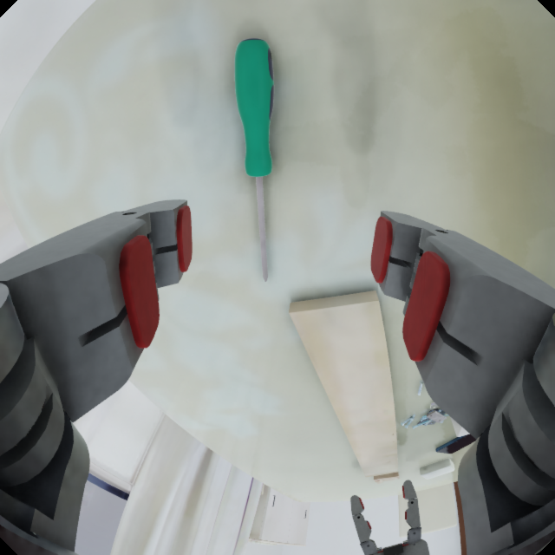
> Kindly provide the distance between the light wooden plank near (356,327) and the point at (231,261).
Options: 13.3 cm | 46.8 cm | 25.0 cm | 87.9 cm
13.3 cm
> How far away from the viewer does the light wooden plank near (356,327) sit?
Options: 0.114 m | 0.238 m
0.238 m
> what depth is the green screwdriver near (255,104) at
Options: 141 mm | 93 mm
141 mm
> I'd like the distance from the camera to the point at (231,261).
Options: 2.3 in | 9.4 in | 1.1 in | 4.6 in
9.4 in
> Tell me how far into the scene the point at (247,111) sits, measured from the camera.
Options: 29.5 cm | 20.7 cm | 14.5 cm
14.5 cm
